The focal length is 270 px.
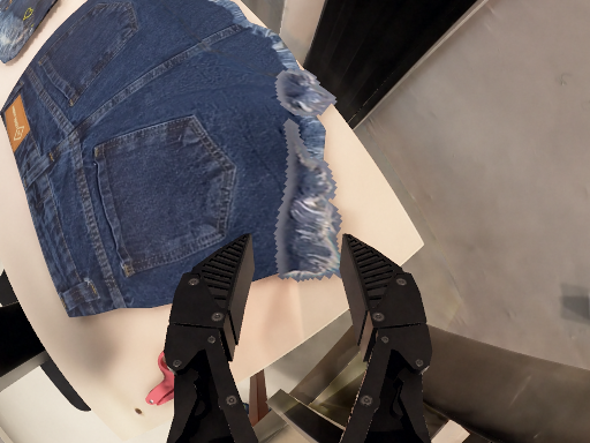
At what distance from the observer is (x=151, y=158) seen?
20.9 centimetres

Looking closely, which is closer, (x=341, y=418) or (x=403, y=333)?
(x=403, y=333)

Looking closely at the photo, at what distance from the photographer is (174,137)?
0.212 m

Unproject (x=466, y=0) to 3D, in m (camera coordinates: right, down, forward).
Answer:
(0.208, -0.269, 0.197)

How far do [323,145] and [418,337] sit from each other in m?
0.183

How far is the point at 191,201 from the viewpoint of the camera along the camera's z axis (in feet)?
0.700

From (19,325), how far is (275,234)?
709 mm

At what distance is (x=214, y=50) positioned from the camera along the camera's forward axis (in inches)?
8.62

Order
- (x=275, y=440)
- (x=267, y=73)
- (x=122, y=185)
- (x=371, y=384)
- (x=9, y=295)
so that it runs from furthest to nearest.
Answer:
(x=9, y=295), (x=275, y=440), (x=267, y=73), (x=122, y=185), (x=371, y=384)

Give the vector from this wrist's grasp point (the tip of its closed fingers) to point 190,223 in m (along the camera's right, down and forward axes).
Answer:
(-0.089, -0.016, 0.042)

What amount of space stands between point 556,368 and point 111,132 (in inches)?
20.56

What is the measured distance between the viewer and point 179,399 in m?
0.068

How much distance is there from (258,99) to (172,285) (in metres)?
0.181

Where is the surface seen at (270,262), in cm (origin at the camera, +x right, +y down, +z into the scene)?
(-2.1, 3.4, 22.2)

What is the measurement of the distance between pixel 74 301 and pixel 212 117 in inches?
8.89

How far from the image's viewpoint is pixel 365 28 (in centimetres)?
37.6

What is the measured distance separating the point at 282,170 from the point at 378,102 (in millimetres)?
384

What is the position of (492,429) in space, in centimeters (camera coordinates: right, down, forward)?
(21.8, 22.9, 17.1)

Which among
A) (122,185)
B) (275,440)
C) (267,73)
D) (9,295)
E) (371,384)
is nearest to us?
(371,384)

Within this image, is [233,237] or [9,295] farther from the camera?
[9,295]

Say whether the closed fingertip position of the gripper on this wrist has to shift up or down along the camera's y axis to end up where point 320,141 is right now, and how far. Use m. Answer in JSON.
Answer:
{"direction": "up", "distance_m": 0.089}

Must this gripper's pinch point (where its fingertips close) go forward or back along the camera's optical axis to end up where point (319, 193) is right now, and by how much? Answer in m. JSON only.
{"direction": "forward", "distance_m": 0.058}

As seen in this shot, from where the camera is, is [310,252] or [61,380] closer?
[310,252]

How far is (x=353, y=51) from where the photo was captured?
1.473 ft

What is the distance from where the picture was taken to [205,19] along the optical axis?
218 mm

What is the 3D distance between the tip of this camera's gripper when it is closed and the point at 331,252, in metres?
0.066

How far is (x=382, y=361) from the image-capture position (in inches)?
3.13
